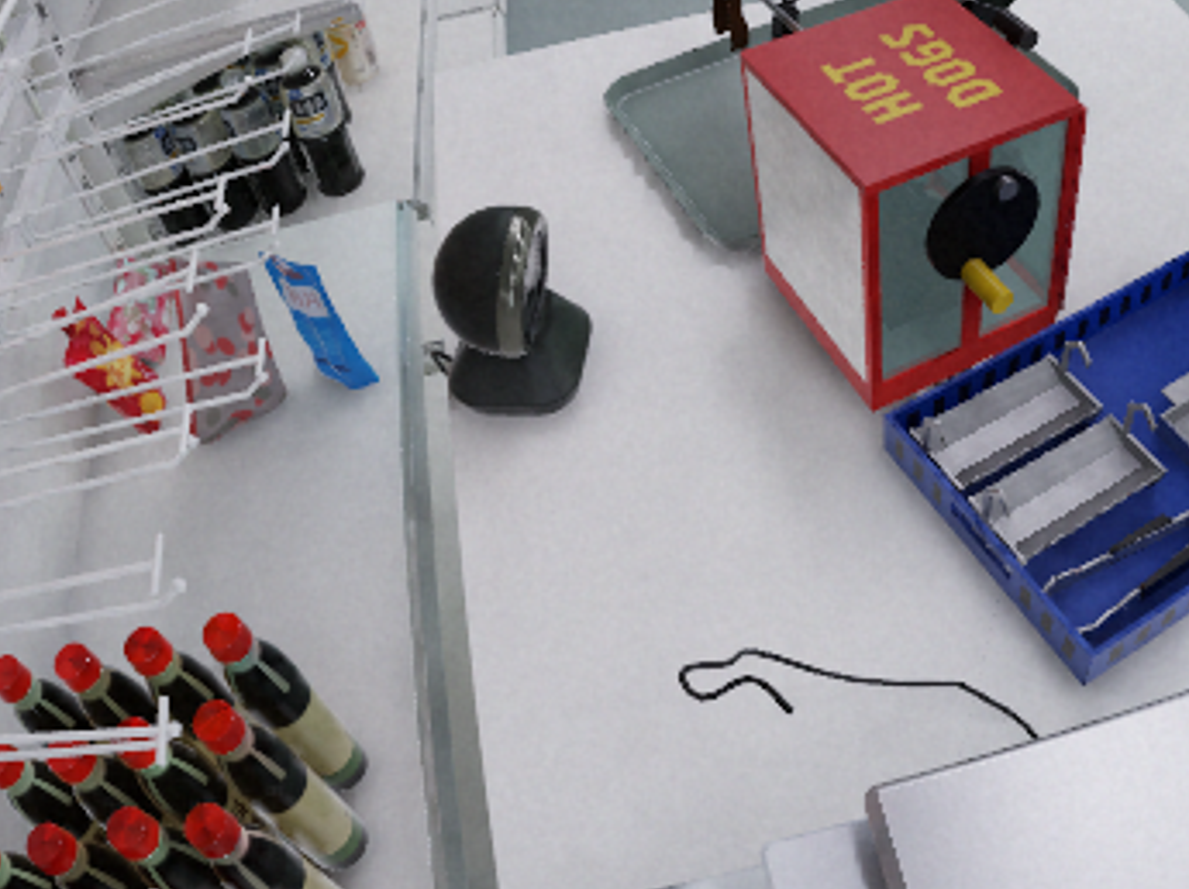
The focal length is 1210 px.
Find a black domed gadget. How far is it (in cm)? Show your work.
Location: (532, 363)
Edge pixels: (494, 207), (531, 416)
Apparent size = sqrt((531 - 494)^2 + (416 - 207)^2) = 212 px
Physical size ≈ 14.4 cm
Depth = focal length * physical size / apparent size = 1210 * 14.4 / 212 = 82.2 cm
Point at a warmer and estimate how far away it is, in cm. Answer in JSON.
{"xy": [925, 201], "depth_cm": 67.6}
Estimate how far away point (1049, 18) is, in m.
1.08
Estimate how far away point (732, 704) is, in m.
0.66
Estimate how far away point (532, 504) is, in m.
0.76
